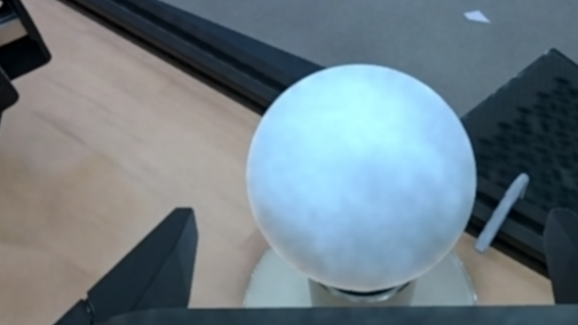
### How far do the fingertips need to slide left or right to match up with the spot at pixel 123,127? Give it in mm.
Left: 124 millimetres

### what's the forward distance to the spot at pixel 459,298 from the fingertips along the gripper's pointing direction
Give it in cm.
7.0 centimetres

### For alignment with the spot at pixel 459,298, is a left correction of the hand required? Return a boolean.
False

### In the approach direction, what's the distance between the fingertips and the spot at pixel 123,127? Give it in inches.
6.5 inches

